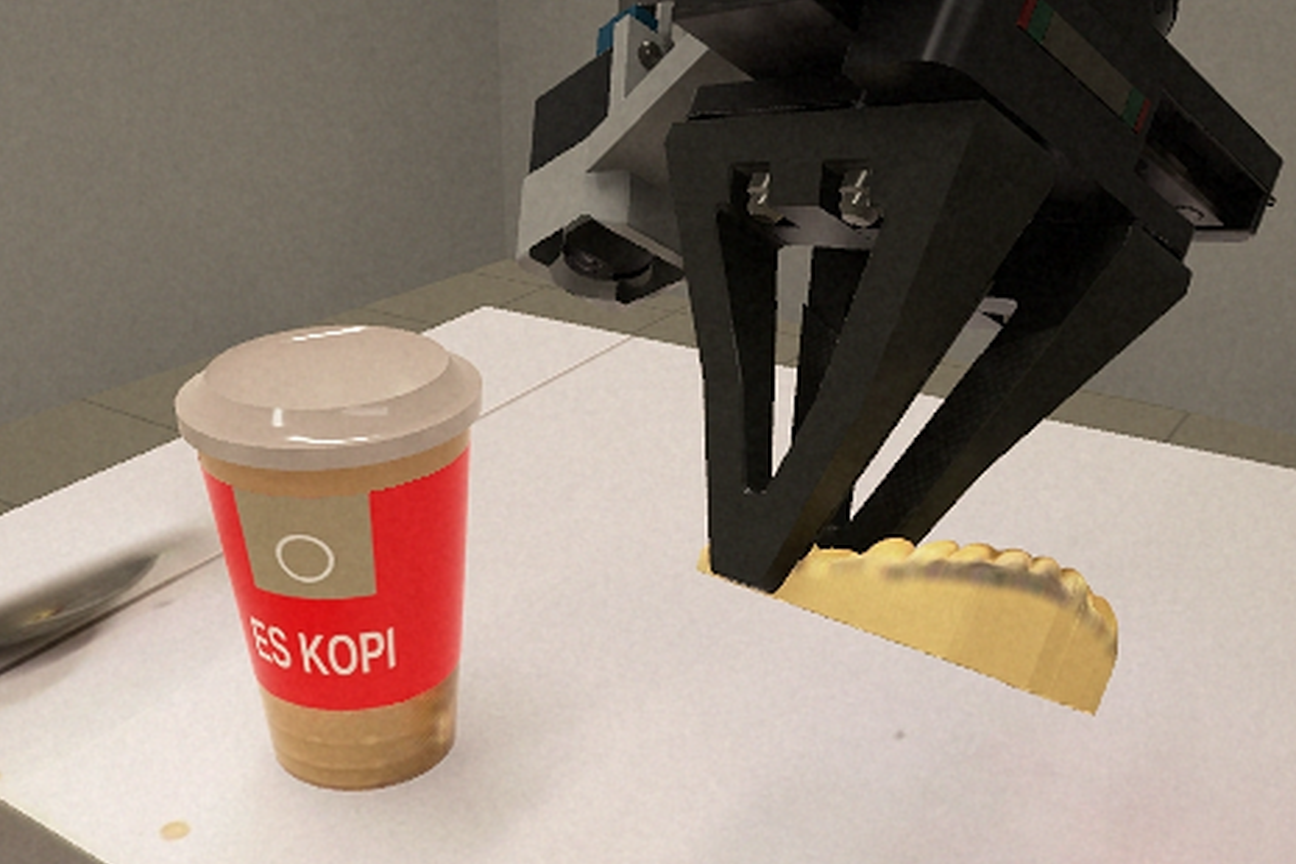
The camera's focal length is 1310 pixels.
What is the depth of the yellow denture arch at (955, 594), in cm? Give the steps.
Real size ≈ 4.6 cm
Endpoints: (832, 549), (1117, 654)
Apparent size = sqrt((1117 - 832)^2 + (654 - 549)^2) = 304 px
Distance from the camera = focal length * real size / apparent size = 1310 * 4.6 / 304 = 19.8 cm
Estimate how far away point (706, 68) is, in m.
0.249
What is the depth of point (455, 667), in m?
0.403
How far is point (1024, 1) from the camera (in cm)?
17.8
